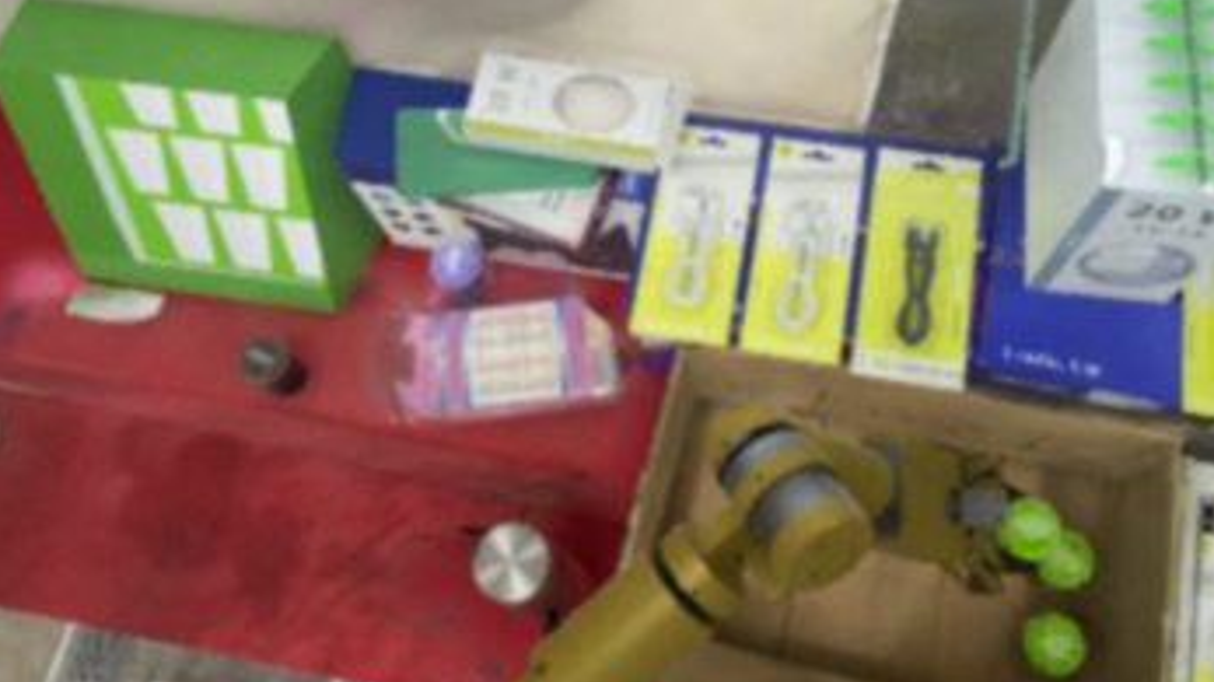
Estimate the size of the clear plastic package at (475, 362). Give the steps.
Real span ≈ 23.6 cm
Endpoints: (388, 373), (615, 345)
Span in pixels = √((615 - 388)² + (373 - 345)²) = 229 px
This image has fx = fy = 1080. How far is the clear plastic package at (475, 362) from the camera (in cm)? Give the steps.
Distance = focal length · real span / span in pixels = 1080 · 23.6 / 229 = 111.3 cm
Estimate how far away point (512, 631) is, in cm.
130.5
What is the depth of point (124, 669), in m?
1.794
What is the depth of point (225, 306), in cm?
118.3
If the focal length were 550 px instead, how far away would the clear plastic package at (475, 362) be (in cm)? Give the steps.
Distance = focal length · real span / span in pixels = 550 · 23.6 / 229 = 56.7 cm
